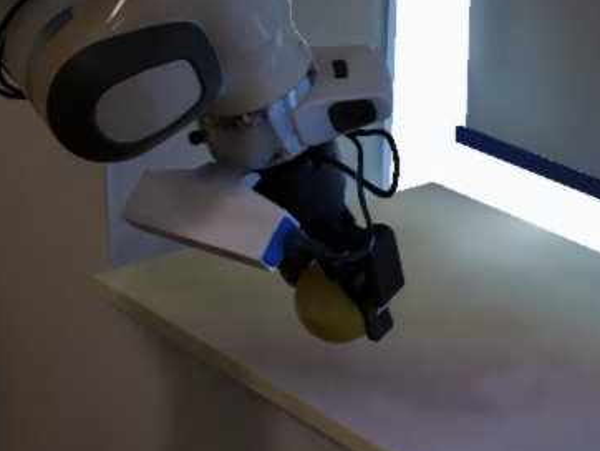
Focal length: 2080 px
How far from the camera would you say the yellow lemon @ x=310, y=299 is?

147 cm

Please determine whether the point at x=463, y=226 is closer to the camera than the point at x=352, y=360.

no

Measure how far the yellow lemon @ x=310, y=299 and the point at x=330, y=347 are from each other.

12 cm

